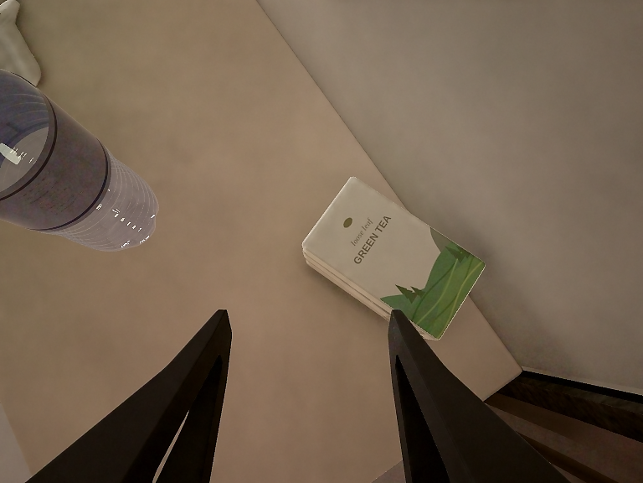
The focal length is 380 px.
1. Give the along-axis distance from the fingertip plane to the small white box at (377, 233).
around 9.7 cm
2. How far are you from the spot at (587, 105)? Measure from the fingertips.
around 11.7 cm
3. Where's the small white box at (377, 233) relative to the claw, left or right?
right
